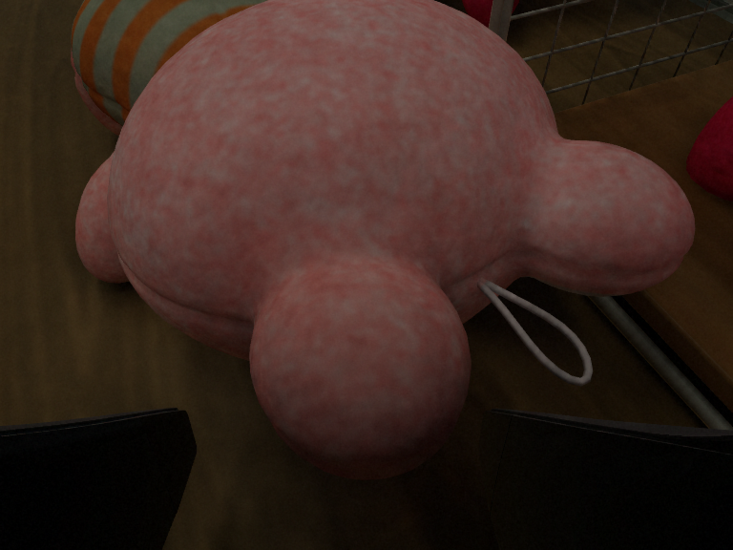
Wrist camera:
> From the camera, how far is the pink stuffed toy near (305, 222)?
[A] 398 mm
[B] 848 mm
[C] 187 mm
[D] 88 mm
D
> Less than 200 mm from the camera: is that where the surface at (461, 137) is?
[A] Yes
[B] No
A
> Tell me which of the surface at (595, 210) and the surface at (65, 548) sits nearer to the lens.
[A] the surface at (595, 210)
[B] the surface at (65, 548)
B
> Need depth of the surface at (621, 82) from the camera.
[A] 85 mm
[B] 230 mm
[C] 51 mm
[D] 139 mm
B
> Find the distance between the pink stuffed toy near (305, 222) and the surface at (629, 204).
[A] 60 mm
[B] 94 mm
A
